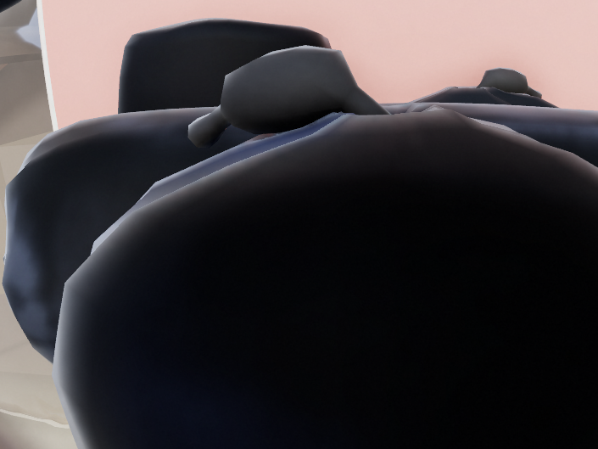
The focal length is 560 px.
Q: Taking pixel <95, 126> as the reference, how far behind it is pixel <533, 58> in depth? I need it in millimeters. Number only.
A: 62
Q: Where along the depth axis is pixel <475, 10>, counting from the camera? I need it in millimeters. Number only.
A: 185
Q: Estimate, in the real 3D scene, the distance from pixel <95, 126> to pixel <475, 10>. I need it in millimeters. Number only.
A: 138
Q: Please give distance of pixel <461, 32> from pixel <57, 282>. I need it in millimeters. Number only.
A: 157
Q: Estimate the true distance between pixel <533, 58> and pixel <368, 54>. I need it in millimeters. Number only.
A: 62
Q: Checking: how far is pixel <57, 282> from my camera right now? I need it in millimeters. Number only.
A: 111
Q: Tell me the distance from the viewpoint to pixel <461, 32>. I need it in millimeters. Number only.
A: 189
